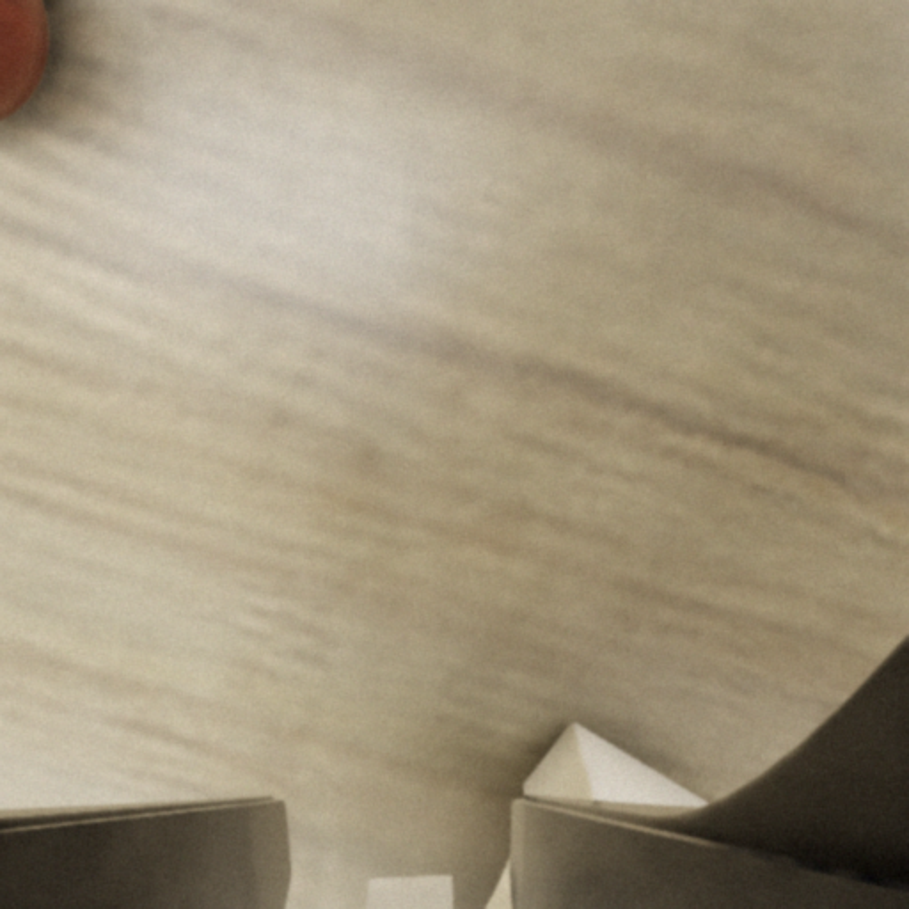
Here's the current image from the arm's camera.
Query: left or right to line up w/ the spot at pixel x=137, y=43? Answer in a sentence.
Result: I'd say left.
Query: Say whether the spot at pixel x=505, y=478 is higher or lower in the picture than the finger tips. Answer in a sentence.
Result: The spot at pixel x=505, y=478 is higher in the picture.
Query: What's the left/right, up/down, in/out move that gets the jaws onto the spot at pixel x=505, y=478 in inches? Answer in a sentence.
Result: The move is 0.5 in right, 1.1 in up and 1.5 in forward.
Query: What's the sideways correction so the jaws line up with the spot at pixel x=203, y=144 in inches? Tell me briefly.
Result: Estimate: 1.1 in left.
